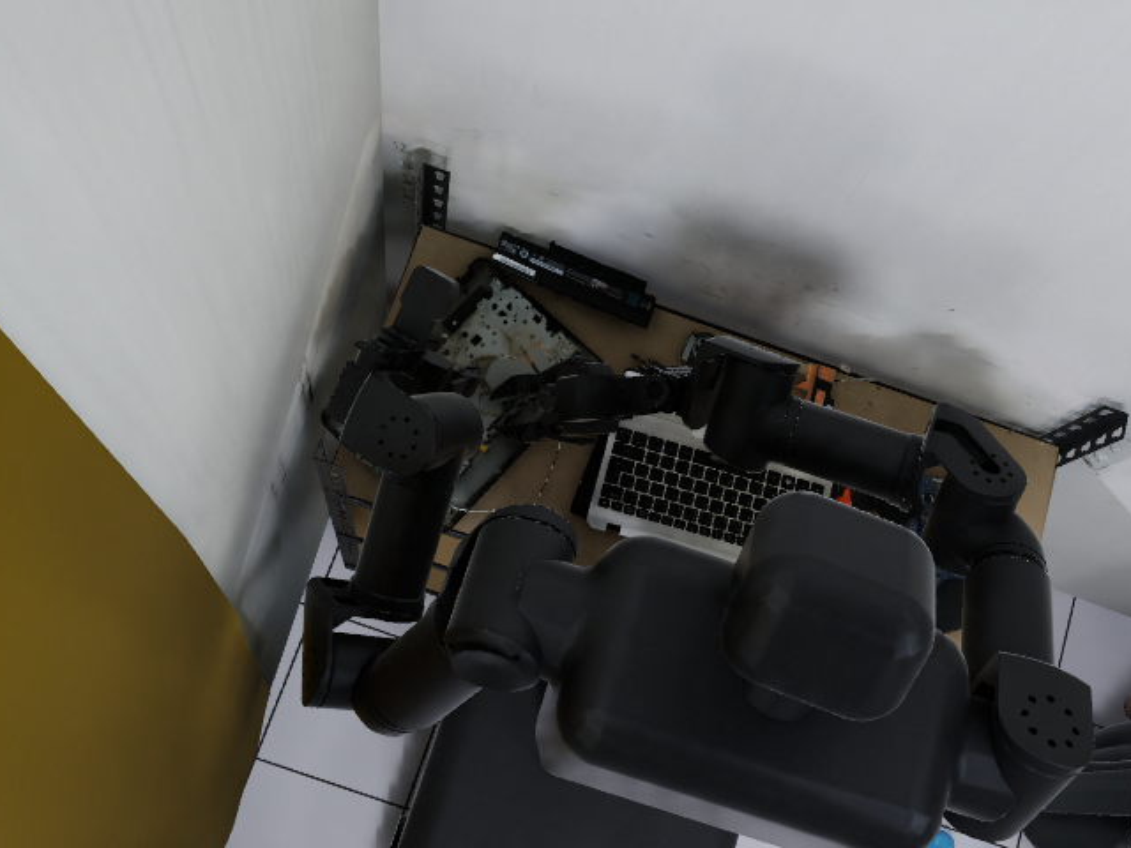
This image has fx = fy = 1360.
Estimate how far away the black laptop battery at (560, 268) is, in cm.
167.4
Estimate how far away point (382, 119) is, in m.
1.535
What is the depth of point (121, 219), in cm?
75.3
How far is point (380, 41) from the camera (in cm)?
137.5
